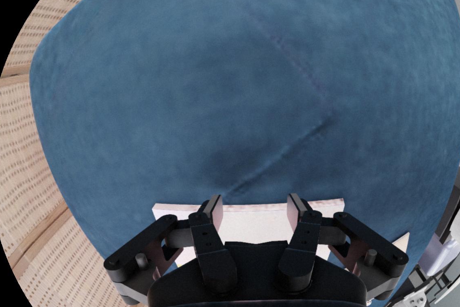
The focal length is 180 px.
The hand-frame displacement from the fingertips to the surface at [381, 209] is 17 cm right, 4 cm down and 4 cm forward.
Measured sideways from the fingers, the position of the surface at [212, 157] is 4 cm left.
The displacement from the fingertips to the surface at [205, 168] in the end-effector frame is 5 cm left, 3 cm up and 3 cm forward.
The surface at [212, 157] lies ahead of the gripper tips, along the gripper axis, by 2 cm.
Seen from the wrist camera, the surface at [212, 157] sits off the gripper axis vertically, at 4 cm up.
